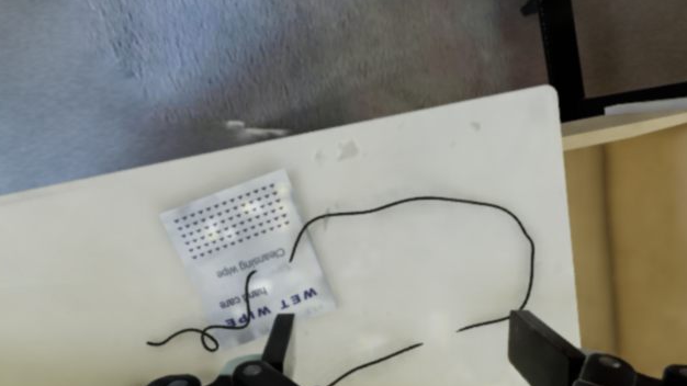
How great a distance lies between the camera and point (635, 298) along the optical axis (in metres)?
0.398

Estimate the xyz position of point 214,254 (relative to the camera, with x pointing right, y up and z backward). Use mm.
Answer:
(-66, -32, -195)

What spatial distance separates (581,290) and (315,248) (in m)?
0.364

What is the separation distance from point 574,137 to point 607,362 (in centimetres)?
21.6

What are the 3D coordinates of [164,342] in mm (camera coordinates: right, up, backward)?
(-94, -78, -198)

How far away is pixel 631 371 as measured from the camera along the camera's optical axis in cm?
10.5

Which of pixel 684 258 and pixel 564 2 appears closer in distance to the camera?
pixel 684 258

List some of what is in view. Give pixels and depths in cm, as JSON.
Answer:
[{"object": "white wet wipe packet", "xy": [215, 243], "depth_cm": 19.4}]

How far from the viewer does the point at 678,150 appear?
1.063 ft

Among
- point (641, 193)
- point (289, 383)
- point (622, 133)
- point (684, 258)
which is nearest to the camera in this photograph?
point (289, 383)

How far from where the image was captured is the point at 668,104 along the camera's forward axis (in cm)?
33.6

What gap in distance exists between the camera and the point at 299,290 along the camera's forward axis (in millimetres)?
201

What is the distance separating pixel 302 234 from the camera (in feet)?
0.652

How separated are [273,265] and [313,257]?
0.021m

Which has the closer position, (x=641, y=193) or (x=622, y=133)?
(x=622, y=133)

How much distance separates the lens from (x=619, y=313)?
426 millimetres

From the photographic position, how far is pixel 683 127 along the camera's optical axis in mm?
317
